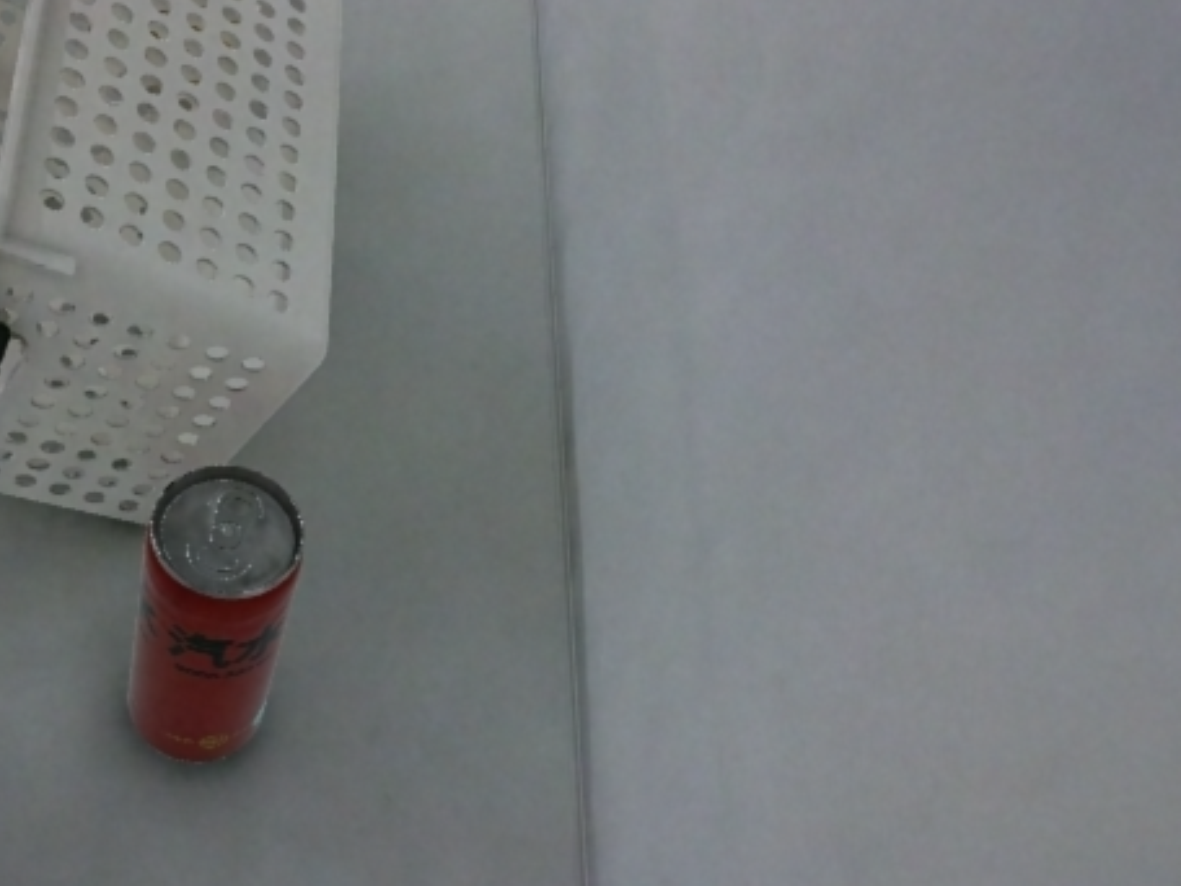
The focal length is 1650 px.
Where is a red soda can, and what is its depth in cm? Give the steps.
Location: (195, 685)
Edges: (139, 595), (284, 631)
Size in the image = √((284 − 139)² + (631 − 595)²) = 149 px
Real size ≈ 5.5 cm
Distance = focal length × real size / size in the image = 1650 × 5.5 / 149 = 60.9 cm
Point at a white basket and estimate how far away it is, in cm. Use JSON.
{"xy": [231, 159], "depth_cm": 65.2}
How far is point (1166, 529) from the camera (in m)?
0.33
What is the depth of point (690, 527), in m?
0.61
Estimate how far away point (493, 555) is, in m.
0.78
